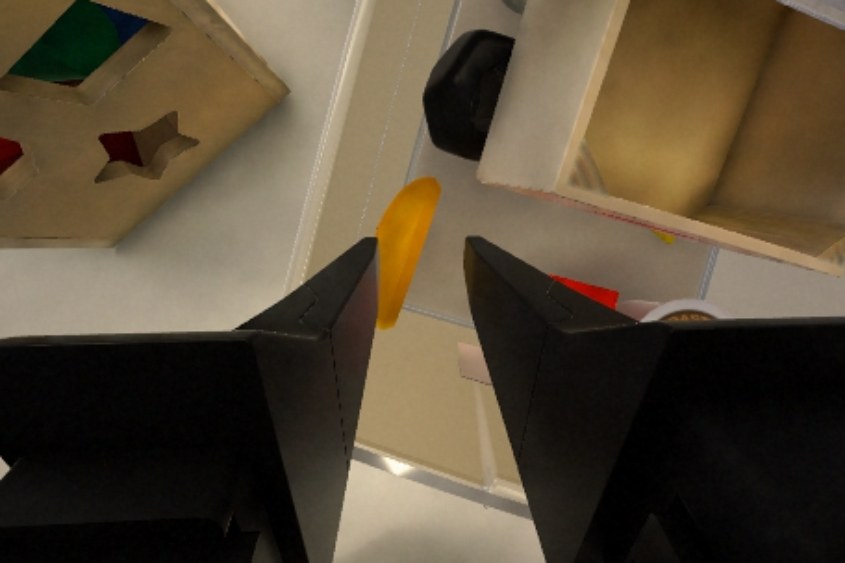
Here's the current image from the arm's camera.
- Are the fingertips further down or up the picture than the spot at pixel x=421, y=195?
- down
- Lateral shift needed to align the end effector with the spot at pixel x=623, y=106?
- 95 mm to the right
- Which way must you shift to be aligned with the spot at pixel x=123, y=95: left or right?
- left
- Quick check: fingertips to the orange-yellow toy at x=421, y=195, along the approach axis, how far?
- 44 mm
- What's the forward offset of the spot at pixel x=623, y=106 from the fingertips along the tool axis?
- 79 mm
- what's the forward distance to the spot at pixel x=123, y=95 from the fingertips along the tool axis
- 62 mm
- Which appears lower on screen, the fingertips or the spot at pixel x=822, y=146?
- the fingertips
